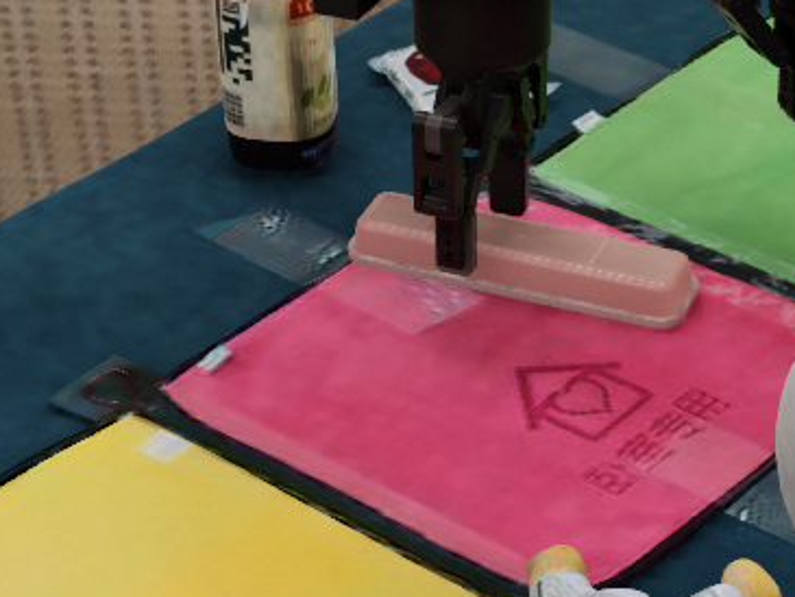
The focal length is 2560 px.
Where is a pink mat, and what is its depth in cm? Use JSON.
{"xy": [384, 415], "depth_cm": 135.6}
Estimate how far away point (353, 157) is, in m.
1.570
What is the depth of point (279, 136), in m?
1.529
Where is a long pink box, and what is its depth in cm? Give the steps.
Location: (665, 282)
Opposite edges: (357, 223), (696, 296)
Apparent size = sqrt((696 - 357)^2 + (296 - 223)^2) = 347 px
Physical size: about 19.8 cm
Depth = focal length * physical size / apparent size = 2560 * 19.8 / 347 = 146.1 cm
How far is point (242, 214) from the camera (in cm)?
151.6
